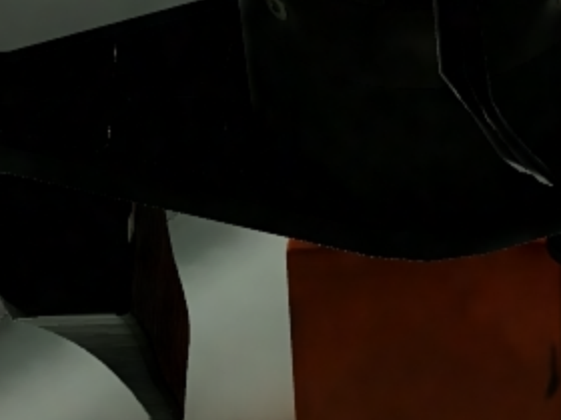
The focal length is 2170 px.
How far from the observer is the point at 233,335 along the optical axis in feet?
1.60

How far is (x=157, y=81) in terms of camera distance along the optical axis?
0.38m

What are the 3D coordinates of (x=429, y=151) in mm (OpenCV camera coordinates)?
(23, -9, 333)

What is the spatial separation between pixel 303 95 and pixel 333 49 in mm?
16

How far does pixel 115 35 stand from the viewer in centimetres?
37.5

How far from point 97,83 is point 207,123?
22 mm

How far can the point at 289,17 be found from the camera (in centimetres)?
31.9

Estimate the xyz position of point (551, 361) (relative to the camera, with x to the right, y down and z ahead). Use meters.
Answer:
(0.050, 0.028, 0.404)

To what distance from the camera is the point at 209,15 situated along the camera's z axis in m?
0.38

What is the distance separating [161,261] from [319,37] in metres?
0.11

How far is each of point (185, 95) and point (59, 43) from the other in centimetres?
2.6

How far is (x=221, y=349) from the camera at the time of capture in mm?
481

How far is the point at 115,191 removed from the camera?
0.36 meters

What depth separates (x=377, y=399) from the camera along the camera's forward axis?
0.41 metres

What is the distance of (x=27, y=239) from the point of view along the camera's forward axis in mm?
383

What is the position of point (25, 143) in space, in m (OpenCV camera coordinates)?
(-0.043, -0.011, 0.363)
